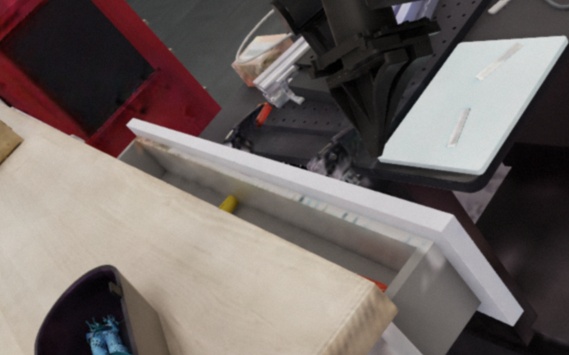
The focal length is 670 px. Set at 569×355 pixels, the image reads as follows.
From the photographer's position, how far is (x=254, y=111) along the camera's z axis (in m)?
1.004

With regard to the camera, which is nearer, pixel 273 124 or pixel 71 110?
pixel 273 124

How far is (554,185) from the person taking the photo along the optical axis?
4.628 ft

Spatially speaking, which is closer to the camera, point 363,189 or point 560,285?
point 363,189

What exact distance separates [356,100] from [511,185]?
987 millimetres

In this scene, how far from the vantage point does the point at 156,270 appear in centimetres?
65.1

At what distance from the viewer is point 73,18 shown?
1902mm

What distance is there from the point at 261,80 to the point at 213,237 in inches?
16.90

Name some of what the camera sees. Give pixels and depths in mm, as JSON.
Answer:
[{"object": "blue rope", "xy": [111, 325], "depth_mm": 602}, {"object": "white square panel", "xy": [458, 98], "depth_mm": 762}]

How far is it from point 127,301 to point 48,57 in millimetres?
1523

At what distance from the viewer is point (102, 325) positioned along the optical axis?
0.618m

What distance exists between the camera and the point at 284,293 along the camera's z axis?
0.511m

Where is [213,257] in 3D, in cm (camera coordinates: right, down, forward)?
(-6.4, 7.2, 60.6)

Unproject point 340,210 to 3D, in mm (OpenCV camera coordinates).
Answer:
(56, 33, 667)

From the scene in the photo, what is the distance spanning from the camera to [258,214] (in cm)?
91.2

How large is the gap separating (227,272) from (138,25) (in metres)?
1.567

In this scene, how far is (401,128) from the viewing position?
79.0 centimetres

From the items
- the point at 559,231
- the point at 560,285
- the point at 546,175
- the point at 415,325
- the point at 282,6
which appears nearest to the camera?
the point at 415,325
